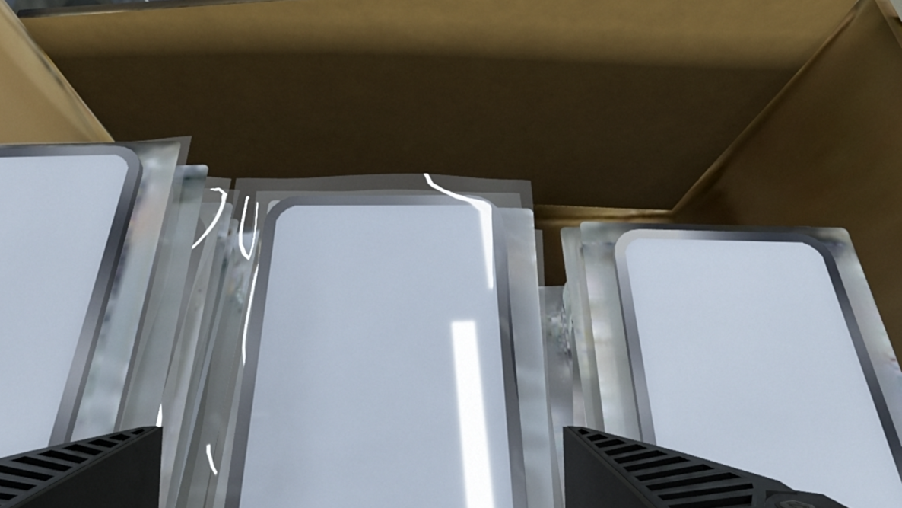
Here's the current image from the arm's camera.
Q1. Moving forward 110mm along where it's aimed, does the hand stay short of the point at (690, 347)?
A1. nope

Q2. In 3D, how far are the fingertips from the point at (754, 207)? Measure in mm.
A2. 276

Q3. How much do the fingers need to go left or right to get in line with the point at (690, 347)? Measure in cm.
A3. 10.3 to the right

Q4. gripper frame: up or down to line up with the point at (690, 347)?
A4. up

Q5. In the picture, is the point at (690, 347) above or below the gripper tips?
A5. above

